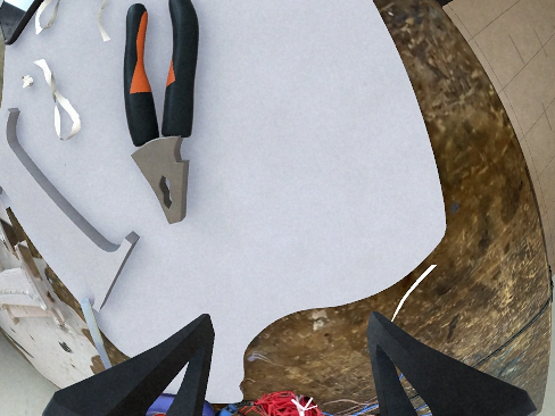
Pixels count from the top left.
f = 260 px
The distance from the camera to pixel x=68, y=314 is 24.6 centimetres.
Measured point to point, pixel x=198, y=133 and pixel x=461, y=331 are 34.5 centimetres apart.
Looking at pixel x=114, y=159 and pixel x=461, y=331, the camera sits closer to pixel x=114, y=159.
